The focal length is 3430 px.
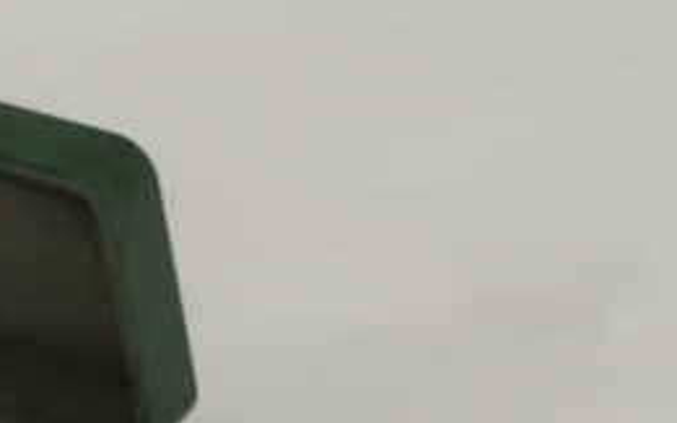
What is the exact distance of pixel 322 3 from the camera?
1042 mm

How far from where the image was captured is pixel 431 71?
0.98 m

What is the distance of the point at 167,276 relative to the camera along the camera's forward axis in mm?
636

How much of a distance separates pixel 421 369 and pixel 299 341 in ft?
0.10

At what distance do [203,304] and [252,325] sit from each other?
1.7 cm

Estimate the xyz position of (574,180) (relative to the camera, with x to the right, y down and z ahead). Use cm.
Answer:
(6.2, -0.8, 90.5)

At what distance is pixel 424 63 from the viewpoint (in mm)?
992

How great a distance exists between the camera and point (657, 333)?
809 millimetres

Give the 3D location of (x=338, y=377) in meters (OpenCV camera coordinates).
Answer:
(0.000, 0.038, 0.778)

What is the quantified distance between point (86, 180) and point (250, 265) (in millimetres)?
226

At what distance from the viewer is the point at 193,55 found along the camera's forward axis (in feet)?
3.25

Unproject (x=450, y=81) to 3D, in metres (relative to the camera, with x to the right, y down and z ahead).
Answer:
(0.032, -0.037, 0.977)

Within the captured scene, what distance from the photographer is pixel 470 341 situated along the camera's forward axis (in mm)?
801

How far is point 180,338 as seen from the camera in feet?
2.11

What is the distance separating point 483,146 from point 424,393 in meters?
0.17

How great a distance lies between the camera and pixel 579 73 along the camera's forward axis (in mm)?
988
